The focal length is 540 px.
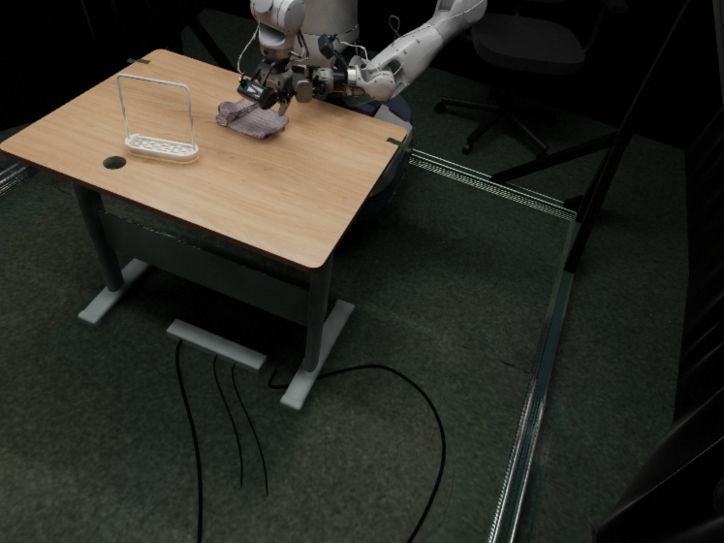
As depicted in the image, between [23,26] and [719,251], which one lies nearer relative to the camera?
[719,251]

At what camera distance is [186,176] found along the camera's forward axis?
3.997 feet

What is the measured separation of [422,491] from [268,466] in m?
0.413

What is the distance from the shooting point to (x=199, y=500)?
1344 mm

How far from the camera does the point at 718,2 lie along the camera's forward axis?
4.179ft

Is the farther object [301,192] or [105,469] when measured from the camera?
[105,469]

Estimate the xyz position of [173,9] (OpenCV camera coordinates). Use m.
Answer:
(-0.868, -1.205, 2.480)

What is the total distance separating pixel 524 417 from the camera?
1.570m

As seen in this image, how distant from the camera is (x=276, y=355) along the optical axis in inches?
66.03

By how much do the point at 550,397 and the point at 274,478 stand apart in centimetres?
87.5

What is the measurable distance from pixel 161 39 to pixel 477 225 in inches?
78.00

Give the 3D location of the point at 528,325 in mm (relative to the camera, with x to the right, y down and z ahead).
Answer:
(582, 188, 1882)

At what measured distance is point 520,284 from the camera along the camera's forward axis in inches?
79.34

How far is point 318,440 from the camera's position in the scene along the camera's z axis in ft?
4.929

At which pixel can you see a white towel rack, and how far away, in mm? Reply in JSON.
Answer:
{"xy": [146, 146], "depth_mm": 1253}

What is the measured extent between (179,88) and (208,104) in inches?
4.25

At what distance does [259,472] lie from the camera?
1.423 m

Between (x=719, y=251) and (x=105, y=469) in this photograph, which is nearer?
(x=105, y=469)
